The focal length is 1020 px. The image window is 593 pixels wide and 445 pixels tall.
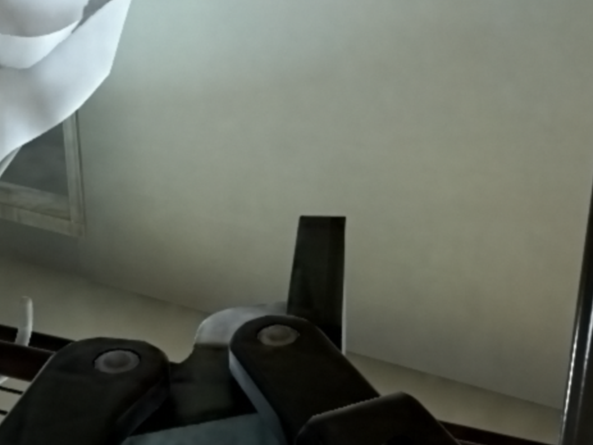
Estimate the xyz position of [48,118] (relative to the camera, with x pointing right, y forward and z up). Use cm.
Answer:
(-11.8, 48.9, 5.0)

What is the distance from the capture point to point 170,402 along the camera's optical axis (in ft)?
0.394

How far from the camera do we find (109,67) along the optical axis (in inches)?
20.89

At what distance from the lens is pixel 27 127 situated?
0.478 m

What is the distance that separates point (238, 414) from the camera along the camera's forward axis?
11.8 centimetres

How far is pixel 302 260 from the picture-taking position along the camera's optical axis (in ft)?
0.484

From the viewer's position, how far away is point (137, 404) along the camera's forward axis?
11.2cm

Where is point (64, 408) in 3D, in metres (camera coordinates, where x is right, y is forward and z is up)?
(-0.024, 0.109, -0.020)

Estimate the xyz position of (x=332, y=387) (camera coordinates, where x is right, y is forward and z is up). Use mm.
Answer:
(4, 111, -18)

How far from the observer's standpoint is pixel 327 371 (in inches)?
4.50

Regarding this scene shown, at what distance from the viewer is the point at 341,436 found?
0.097 m

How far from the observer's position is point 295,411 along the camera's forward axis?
107mm
